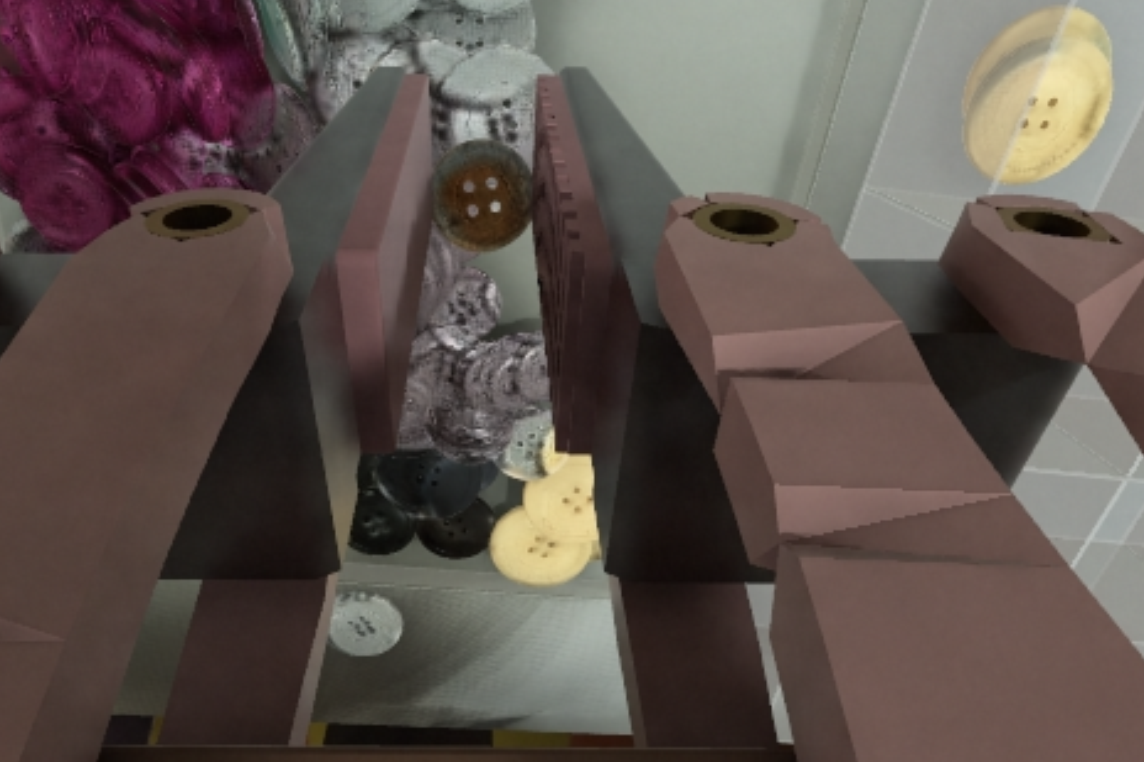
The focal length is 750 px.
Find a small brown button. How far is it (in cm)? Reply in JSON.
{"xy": [514, 205], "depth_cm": 11.0}
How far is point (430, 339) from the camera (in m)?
0.180
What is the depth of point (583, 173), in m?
0.068
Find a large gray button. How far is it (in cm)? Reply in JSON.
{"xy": [363, 635], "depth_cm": 24.1}
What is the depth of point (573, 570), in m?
0.221
